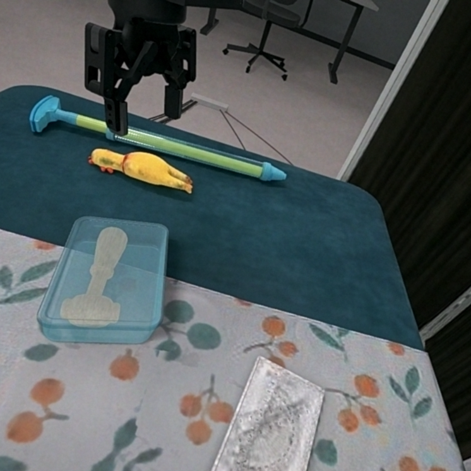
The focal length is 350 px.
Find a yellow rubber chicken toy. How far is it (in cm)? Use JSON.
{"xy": [162, 175], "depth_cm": 51.8}
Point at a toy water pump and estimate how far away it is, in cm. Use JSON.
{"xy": [139, 137], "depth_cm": 57.9}
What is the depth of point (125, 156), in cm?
51.9
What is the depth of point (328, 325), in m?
0.448
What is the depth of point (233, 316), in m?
0.412
